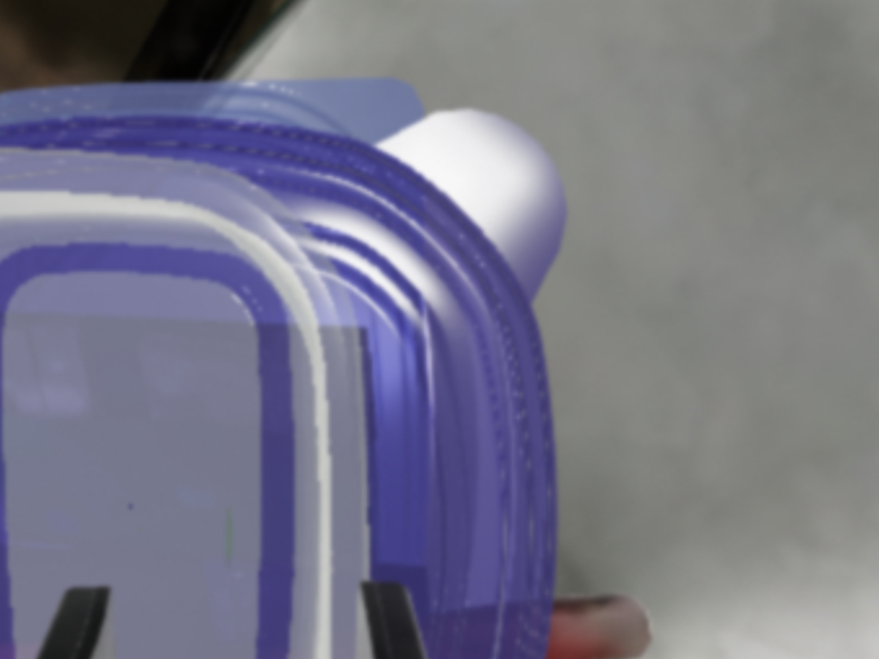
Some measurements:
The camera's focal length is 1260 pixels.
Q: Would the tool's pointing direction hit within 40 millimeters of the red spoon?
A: no
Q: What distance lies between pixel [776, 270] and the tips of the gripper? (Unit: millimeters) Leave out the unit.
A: 197
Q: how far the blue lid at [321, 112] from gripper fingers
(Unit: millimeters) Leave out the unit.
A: 131
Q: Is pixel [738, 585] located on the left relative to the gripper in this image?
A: no
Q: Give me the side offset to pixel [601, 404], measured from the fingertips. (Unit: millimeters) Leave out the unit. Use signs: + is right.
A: 87
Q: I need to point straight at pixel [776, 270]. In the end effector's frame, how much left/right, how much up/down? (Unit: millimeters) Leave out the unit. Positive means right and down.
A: [127, -27]
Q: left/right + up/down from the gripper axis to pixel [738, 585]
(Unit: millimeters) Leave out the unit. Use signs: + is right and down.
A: [121, 51]
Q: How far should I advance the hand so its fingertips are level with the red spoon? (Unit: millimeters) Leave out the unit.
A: 88
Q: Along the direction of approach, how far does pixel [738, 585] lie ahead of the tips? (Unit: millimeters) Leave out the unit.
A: 141
